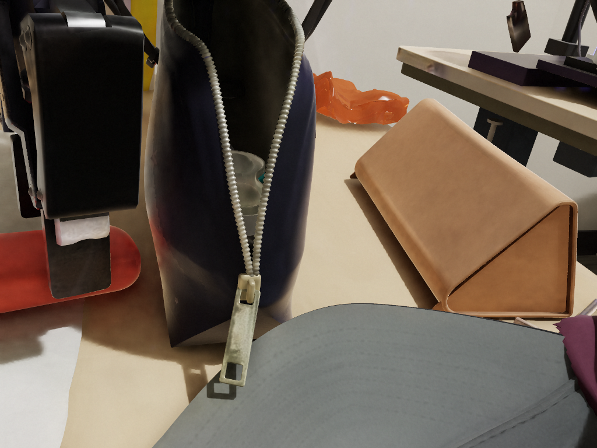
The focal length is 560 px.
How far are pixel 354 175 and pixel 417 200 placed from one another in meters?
0.09

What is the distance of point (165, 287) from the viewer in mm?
234

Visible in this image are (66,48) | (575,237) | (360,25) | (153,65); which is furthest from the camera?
(360,25)

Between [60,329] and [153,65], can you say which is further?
[153,65]

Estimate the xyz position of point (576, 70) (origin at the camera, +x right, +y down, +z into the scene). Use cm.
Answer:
(36.2, -19.9, 72.9)

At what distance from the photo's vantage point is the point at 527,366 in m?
0.18

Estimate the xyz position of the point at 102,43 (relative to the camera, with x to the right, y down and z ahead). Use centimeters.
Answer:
(-4.9, -4.6, 14.2)

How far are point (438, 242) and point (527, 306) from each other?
0.05 m

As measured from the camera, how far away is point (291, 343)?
0.20m

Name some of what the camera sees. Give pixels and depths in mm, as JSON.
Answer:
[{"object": "dark blue pencil case", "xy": [241, 305], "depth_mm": 195}, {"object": "orange plastic bag", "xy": [360, 104], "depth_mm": 523}, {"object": "tan glasses case", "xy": [484, 242], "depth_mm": 259}]

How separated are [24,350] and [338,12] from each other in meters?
1.34

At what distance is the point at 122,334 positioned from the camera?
22.2 cm

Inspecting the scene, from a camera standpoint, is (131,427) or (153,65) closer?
(131,427)

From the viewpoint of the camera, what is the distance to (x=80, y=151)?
155mm

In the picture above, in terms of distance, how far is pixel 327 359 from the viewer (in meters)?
0.19

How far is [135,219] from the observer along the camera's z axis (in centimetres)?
30.6

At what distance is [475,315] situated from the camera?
26.7 centimetres

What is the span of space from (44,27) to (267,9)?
12.9 cm
